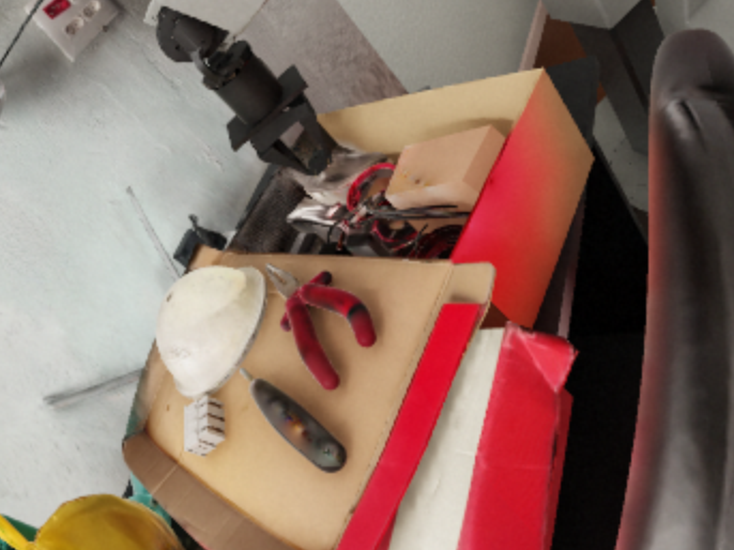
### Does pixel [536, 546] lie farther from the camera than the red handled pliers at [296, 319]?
no

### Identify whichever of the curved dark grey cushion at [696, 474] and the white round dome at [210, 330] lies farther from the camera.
the white round dome

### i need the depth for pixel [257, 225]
around 0.679m

